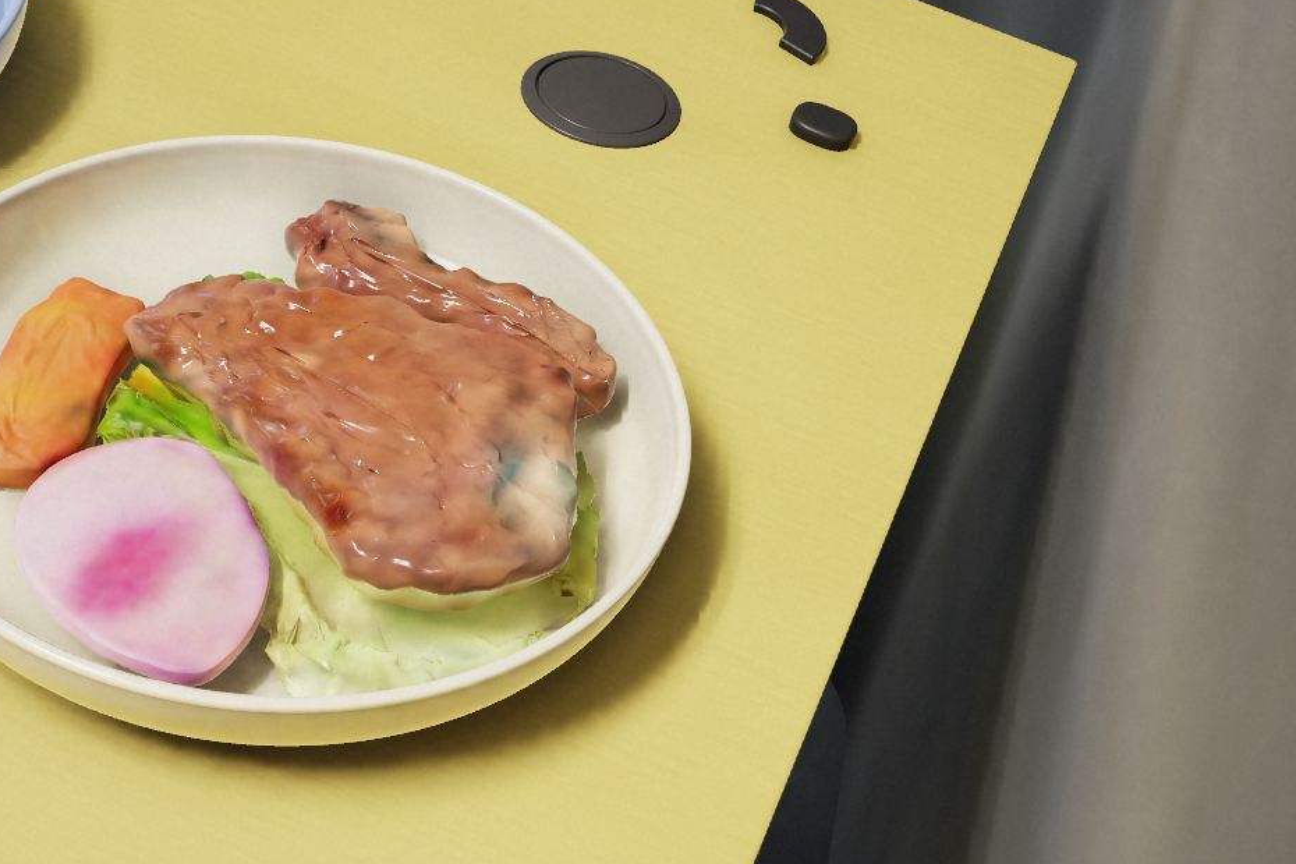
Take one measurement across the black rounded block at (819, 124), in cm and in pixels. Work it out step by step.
Real size ~ 2.4 cm
Edges: (792, 114), (855, 139)
Size in pixels = sqrt((855 - 792)**2 + (139 - 114)**2) = 68 px
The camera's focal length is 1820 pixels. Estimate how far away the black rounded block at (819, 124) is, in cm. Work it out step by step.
Distance from the camera = focal length * real size / size in pixels = 1820 * 2.4 / 68 = 64.2 cm
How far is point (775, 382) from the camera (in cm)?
55.9
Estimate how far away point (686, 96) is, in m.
0.662
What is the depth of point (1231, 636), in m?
0.305
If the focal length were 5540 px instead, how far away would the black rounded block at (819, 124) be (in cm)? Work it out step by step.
Distance from the camera = focal length * real size / size in pixels = 5540 * 2.4 / 68 = 195.5 cm
